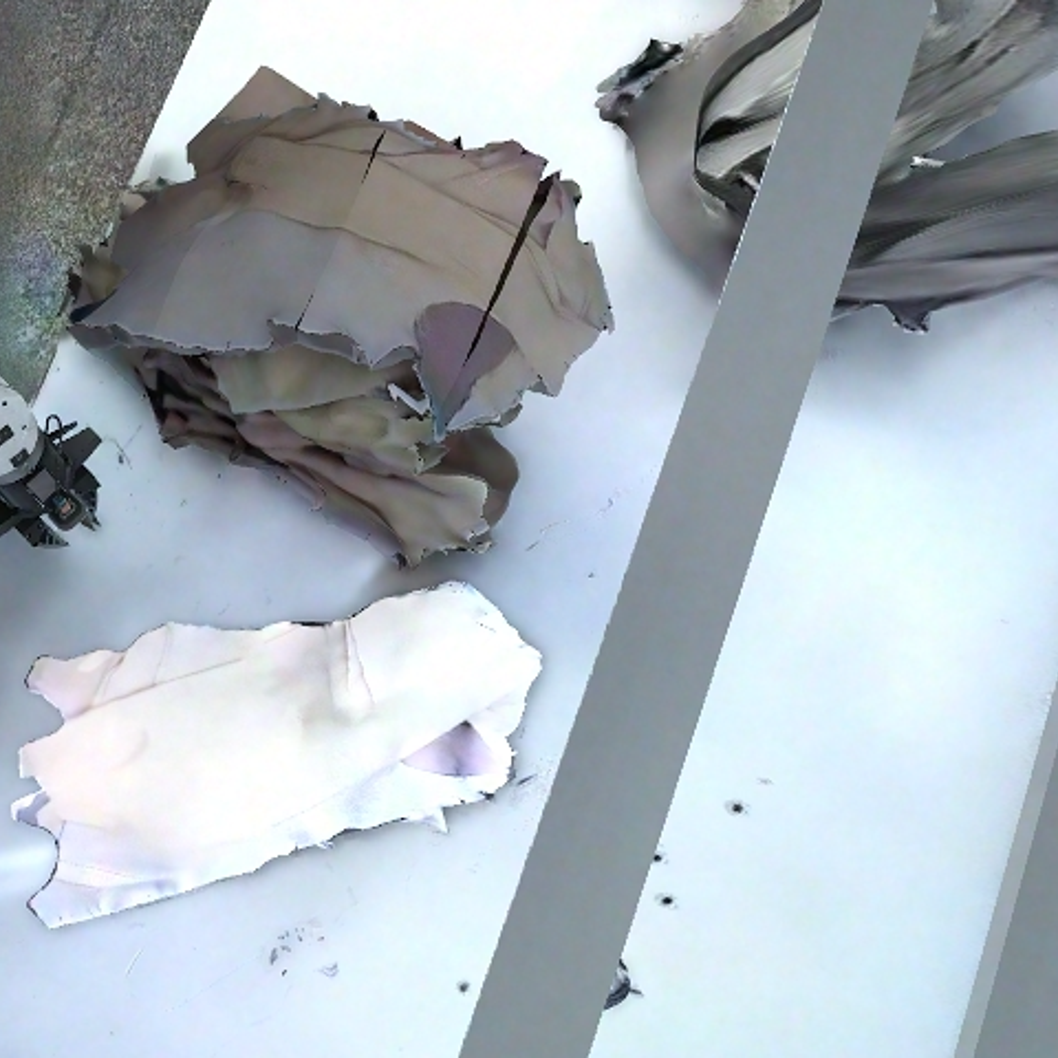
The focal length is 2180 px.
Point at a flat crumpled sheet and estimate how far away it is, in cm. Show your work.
Position in the image: (327, 704)
Edge pixels: (31, 794), (539, 670)
Size in pixels = sqrt((539 - 31)**2 + (794 - 670)**2) = 523 px
Actual size ~ 57.6 cm
Distance from the camera = focal length * actual size / size in pixels = 2180 * 57.6 / 523 = 240.1 cm
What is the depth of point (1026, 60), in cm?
250.2
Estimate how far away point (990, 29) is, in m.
2.494
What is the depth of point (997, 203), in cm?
247.6
